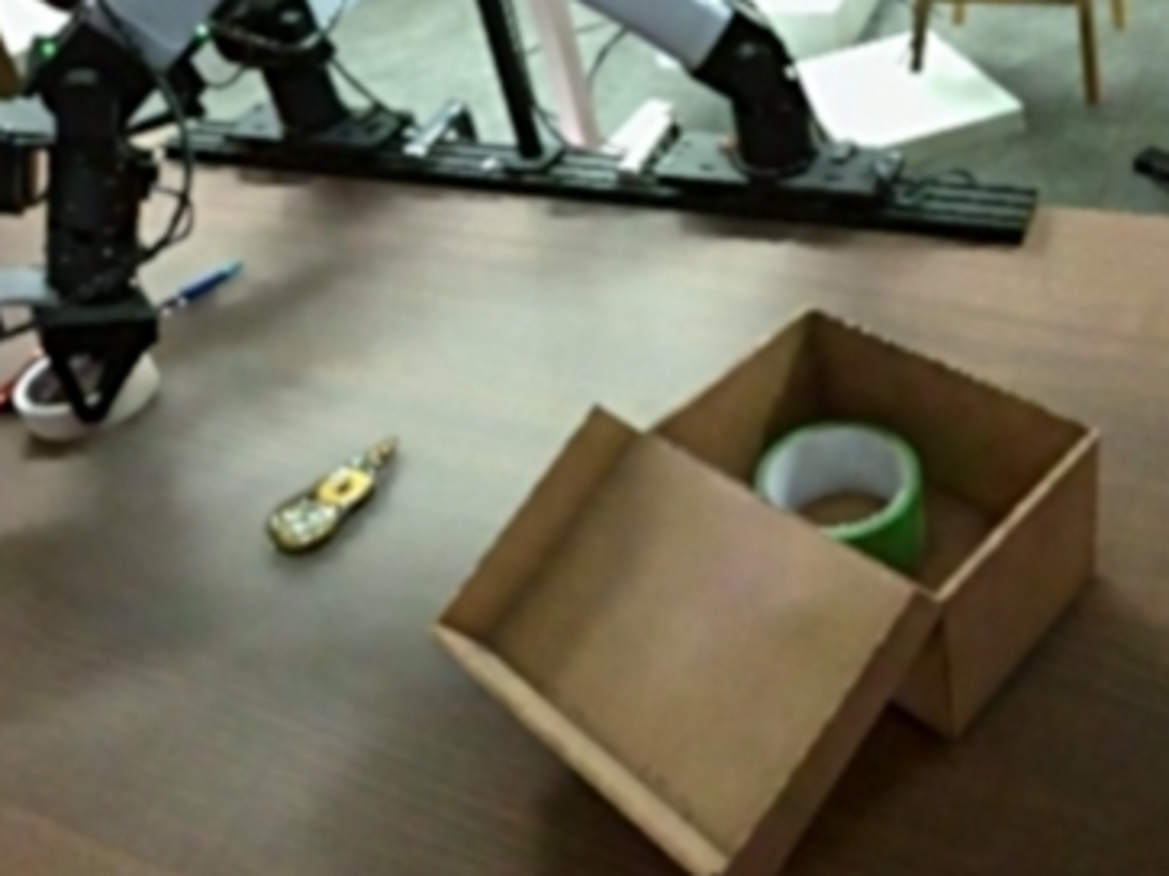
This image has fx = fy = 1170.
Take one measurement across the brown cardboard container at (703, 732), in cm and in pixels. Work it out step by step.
Actual span ≈ 23.6 cm
Opposite edges: (596, 403), (972, 716)
Span in pixels = √((972 − 596)² + (716 − 403)²) = 489 px
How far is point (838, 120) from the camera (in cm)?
257.3
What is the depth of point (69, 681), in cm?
66.0
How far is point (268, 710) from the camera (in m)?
0.624
